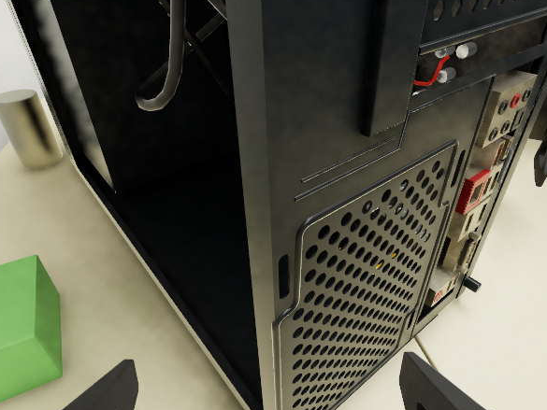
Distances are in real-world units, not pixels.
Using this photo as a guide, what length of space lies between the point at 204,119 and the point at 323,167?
0.33 m

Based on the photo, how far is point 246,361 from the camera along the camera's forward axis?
250 mm

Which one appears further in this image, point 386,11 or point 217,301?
point 217,301

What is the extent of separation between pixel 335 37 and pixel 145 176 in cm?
34.7

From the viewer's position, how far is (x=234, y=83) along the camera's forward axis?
0.294 feet

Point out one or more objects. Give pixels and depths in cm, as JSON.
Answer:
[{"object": "tin", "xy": [21, 123], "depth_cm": 43.9}]

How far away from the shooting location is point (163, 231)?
0.36 m

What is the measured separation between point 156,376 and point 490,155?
0.798ft

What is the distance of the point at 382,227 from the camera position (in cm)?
14.9

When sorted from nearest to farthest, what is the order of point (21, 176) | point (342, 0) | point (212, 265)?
1. point (342, 0)
2. point (212, 265)
3. point (21, 176)

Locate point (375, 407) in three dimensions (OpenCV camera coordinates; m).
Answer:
(0.062, 0.124, 0.227)

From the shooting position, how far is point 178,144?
0.40m

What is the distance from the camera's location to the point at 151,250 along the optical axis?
34.0 cm

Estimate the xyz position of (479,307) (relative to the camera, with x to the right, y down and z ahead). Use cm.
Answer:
(15.7, 7.9, 28.4)

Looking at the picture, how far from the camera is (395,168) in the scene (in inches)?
5.25

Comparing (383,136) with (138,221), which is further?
(138,221)

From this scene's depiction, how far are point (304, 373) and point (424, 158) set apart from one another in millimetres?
107

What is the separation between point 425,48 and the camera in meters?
0.11
